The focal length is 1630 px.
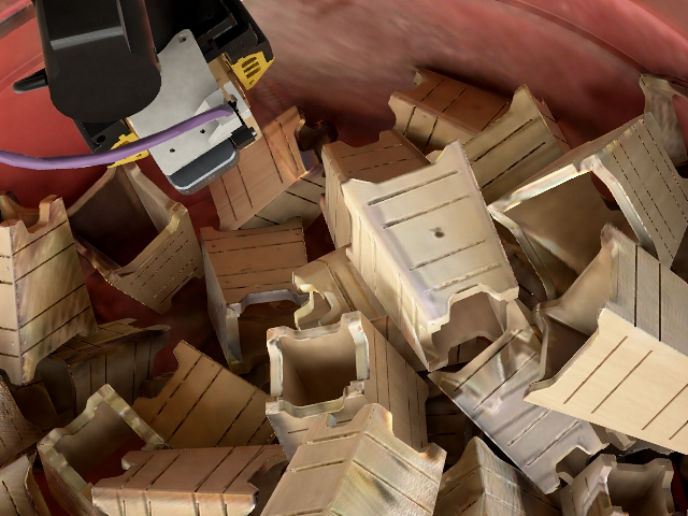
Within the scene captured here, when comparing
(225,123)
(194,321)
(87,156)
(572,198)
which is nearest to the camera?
(87,156)

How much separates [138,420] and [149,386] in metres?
0.117

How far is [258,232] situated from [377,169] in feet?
0.472

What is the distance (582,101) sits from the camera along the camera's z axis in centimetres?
116.8

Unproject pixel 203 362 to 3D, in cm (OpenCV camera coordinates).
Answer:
(-9.6, 7.2, 111.7)

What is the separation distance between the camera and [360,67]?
122.4 cm

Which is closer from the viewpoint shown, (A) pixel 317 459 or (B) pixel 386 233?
(A) pixel 317 459

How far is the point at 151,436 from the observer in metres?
1.053

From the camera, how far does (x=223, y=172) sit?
36.58 inches

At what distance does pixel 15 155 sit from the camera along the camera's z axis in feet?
2.695

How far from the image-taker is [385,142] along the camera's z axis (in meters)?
1.146

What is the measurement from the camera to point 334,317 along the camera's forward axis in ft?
3.335

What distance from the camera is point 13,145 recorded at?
3.789ft

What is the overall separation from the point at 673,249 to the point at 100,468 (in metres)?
0.498

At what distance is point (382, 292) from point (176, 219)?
23.0 cm

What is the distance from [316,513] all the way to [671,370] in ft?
0.677

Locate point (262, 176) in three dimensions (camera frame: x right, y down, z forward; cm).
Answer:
(-6.1, -6.1, 123.3)

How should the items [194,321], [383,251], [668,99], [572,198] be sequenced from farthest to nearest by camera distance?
[194,321] → [668,99] → [572,198] → [383,251]

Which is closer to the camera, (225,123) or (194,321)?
(225,123)

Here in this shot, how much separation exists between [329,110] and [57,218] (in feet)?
0.808

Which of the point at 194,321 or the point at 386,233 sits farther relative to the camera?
the point at 194,321

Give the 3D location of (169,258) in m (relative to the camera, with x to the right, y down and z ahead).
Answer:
(-0.129, 0.000, 1.204)

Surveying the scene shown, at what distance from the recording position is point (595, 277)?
93.5 centimetres
